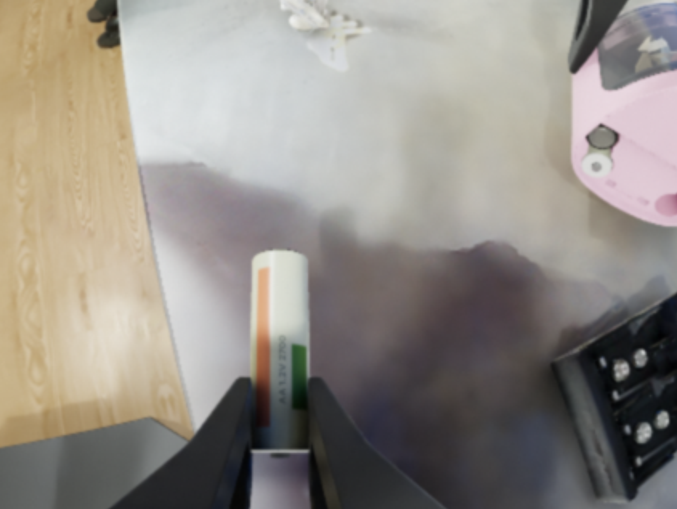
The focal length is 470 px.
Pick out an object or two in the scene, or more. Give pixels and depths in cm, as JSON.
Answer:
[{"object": "white hair clip", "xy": [304, 7], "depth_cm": 21.0}, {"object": "pink pencil sharpener", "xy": [669, 137], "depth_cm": 15.1}]

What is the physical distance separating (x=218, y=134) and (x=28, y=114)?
1495 millimetres

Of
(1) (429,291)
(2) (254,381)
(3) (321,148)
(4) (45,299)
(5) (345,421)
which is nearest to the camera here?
(5) (345,421)

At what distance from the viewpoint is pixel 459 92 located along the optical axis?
0.241 metres

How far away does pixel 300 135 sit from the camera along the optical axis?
8.66 inches

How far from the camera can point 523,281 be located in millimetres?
201

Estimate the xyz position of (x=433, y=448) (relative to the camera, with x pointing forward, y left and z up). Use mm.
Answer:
(171, -38, -75)

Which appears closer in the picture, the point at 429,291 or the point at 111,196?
the point at 429,291

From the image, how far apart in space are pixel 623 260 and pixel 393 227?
0.399 ft

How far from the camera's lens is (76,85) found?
134.0 cm

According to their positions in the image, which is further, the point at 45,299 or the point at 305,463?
the point at 45,299

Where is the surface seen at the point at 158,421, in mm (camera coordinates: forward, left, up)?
(769, 319, -301)

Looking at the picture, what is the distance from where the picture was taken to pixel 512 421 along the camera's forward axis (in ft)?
0.582

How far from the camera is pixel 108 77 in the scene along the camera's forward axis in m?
1.360

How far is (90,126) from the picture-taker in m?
1.281

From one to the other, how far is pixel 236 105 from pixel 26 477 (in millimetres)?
866

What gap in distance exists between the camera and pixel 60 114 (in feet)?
4.235

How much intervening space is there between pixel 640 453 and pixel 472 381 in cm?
8.6
